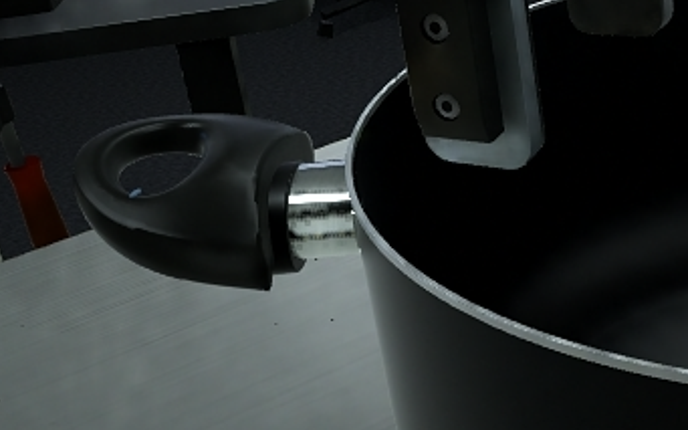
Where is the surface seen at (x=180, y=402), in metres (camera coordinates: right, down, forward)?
(-0.056, 0.064, 0.407)

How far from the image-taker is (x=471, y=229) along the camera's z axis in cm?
38.4

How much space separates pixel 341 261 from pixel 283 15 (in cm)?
17.6

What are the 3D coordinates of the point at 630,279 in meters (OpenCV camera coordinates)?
(0.102, 0.023, 0.412)

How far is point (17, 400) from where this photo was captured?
426 mm

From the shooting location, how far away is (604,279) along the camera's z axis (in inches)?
16.19

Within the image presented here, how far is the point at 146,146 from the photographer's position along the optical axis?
0.326m

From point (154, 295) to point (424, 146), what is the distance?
167 millimetres

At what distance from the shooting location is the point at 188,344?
441 millimetres

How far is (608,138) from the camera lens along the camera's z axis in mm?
408

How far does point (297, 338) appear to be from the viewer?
1.415 ft

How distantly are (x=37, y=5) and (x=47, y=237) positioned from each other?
147 mm

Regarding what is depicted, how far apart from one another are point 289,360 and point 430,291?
7.57 inches

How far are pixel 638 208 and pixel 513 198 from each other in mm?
55

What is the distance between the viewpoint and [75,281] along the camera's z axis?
50.0cm

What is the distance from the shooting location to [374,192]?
0.318 metres

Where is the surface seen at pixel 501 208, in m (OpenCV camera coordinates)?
(0.053, -0.002, 0.394)

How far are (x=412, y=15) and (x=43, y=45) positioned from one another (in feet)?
1.488
